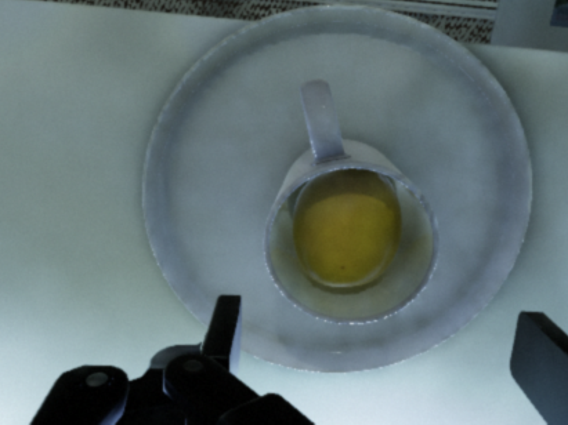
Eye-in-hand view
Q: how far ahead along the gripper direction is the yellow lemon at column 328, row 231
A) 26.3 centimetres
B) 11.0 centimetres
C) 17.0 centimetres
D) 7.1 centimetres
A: B) 11.0 centimetres
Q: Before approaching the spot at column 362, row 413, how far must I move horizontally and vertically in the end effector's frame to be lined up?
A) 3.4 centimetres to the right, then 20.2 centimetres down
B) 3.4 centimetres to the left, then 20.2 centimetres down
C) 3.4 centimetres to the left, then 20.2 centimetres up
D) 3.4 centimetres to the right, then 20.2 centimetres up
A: A) 3.4 centimetres to the right, then 20.2 centimetres down
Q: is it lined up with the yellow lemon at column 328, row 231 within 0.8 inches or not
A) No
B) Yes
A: B) Yes
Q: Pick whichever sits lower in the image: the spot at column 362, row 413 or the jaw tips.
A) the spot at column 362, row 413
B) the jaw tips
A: A) the spot at column 362, row 413
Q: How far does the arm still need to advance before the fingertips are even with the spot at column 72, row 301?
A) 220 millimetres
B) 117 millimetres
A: A) 220 millimetres
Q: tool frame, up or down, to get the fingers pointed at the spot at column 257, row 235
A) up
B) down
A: B) down
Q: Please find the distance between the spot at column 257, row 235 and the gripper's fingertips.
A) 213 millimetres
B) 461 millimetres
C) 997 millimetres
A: A) 213 millimetres
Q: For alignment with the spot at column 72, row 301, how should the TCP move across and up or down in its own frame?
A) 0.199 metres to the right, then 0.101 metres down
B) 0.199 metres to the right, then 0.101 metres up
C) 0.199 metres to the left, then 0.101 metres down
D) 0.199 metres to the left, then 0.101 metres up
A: C) 0.199 metres to the left, then 0.101 metres down
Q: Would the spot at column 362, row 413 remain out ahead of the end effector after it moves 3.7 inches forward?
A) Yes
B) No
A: A) Yes
